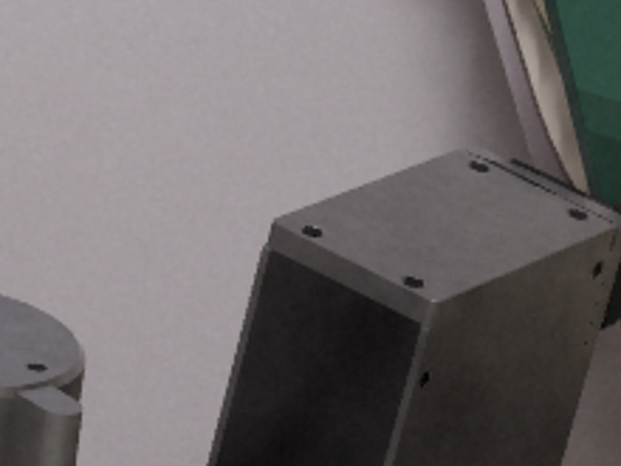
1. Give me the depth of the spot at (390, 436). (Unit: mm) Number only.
1026
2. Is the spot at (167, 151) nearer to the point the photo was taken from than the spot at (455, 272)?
no
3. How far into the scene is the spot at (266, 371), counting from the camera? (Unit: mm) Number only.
1040
